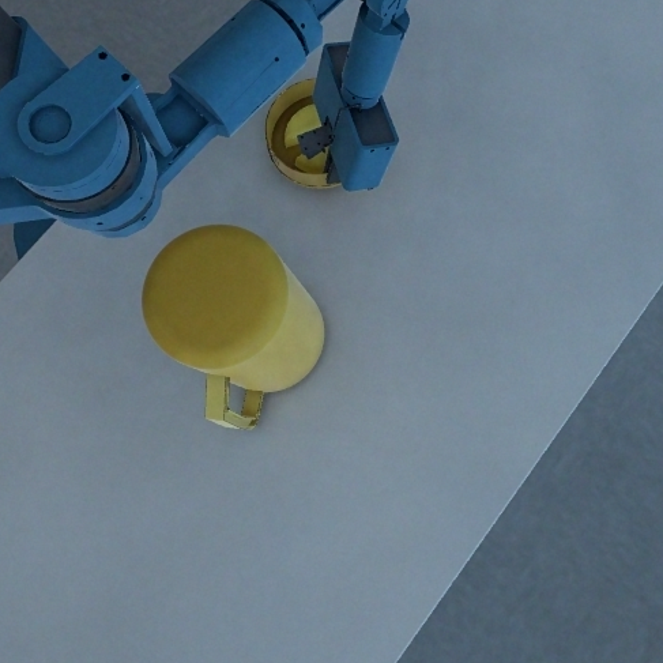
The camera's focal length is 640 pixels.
Prompt: Does the yellow jug seen at (256, 306) sit beyond the 290mm mark from the camera?
Response: Yes

Prompt: For this image, determine the depth of point (373, 302). Measure in mm.
Response: Roughly 829mm

Prompt: Is the distance from the camera to point (247, 471) smaller than the distance from the camera to point (188, 274)?
Response: No

Prompt: what depth is point (403, 429) at
Measure in mm.
Response: Roughly 800mm

Prompt: Give the 3D distance separating point (373, 302) and the yellow jug seen at (256, 306). Measure in mm.
Response: Roughly 277mm

Prompt: Length of the straight line joining point (249, 213) and point (403, 429) (mm)?
Response: Roughly 353mm

Prompt: Camera-to-point (172, 232) range (mm)?
Response: Roughly 876mm

Prompt: Need depth of point (305, 101) from the camera. Measure in mm.
Response: Roughly 865mm

